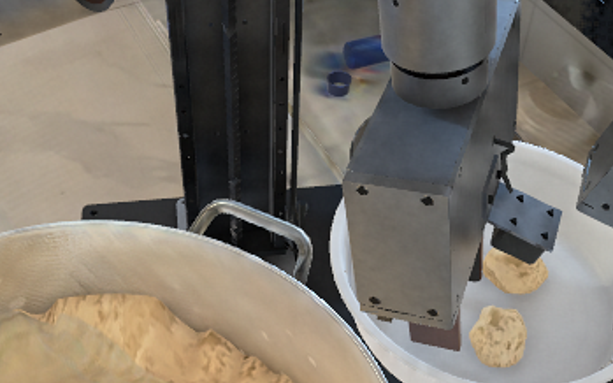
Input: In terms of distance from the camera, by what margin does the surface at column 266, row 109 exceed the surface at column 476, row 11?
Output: 823 millimeters.
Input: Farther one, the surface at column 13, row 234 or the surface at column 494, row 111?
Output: The surface at column 13, row 234.
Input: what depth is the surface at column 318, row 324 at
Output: 574 millimeters.
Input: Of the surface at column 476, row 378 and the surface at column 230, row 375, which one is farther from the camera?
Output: The surface at column 230, row 375.
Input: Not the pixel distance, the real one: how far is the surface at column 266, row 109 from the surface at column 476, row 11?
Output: 832 millimeters.
